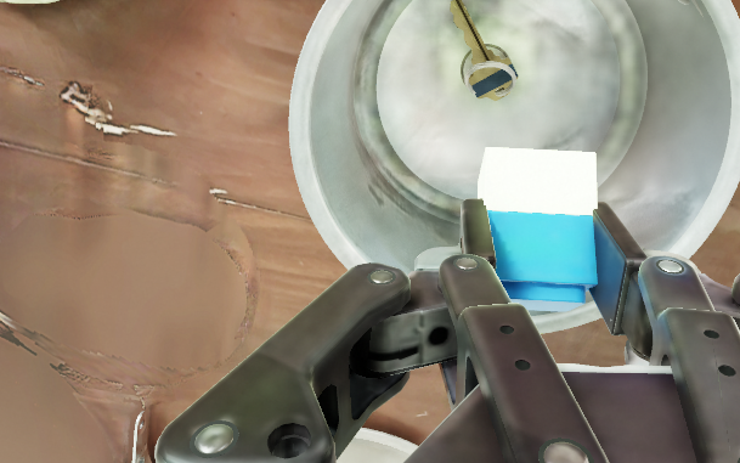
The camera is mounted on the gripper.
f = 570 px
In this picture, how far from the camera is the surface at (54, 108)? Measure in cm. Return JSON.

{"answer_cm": 28.8}

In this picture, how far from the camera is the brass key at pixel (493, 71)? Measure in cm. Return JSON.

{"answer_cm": 24.6}

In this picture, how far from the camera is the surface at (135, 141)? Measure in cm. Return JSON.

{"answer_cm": 29.1}

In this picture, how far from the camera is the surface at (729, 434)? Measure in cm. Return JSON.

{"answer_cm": 7.4}

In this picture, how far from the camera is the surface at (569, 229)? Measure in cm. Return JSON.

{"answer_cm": 15.3}

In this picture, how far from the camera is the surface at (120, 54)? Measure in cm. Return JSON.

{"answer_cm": 27.2}

